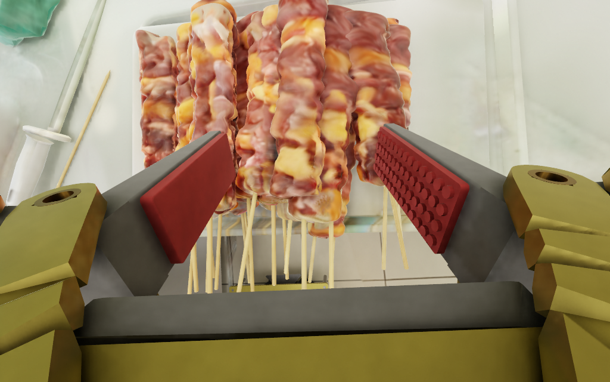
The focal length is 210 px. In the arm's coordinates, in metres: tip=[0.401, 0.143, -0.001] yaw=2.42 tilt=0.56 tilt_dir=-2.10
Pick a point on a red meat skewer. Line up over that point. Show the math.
Red meat skewer: pixel (298, 175)
Where the gripper would land: (314, 168)
Gap right in the picture ~ -0.014 m
Gap up in the picture ~ -0.005 m
Picture right, in the arm's axes = (cos(yaw), sin(yaw)) = (cos(2.42), sin(2.42)) = (-0.751, 0.661)
Picture up, in the arm's axes = (-sin(yaw), cos(yaw)) = (-0.661, -0.751)
Move = gap right * picture right + gap up * picture up = -0.014 * (-0.751, 0.661) + (-0.005) * (-0.661, -0.751) = (0.014, -0.005) m
New position = tip + move = (0.401, 0.143) + (0.014, -0.005) = (0.415, 0.138) m
Length of the move = sqrt(0.014**2 + (-0.005)**2) = 0.015 m
Lined up already (within 0.02 m)? 0.015 < 0.02, so yes
